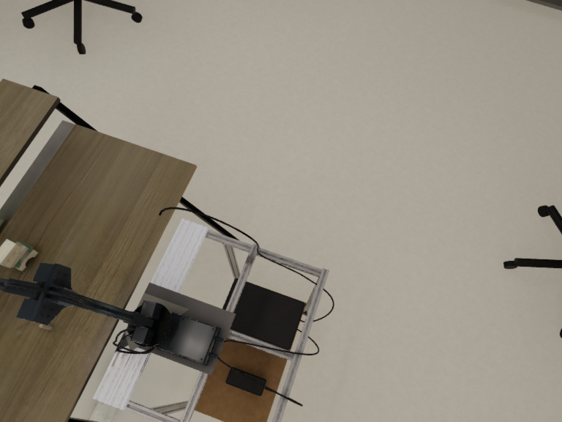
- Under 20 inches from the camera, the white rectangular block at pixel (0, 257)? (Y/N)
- N
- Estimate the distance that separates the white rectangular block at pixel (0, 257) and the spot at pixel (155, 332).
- 16.9 inches
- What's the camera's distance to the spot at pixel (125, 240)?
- 45.8 inches
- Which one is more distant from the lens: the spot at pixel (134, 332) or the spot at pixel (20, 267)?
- The spot at pixel (20, 267)
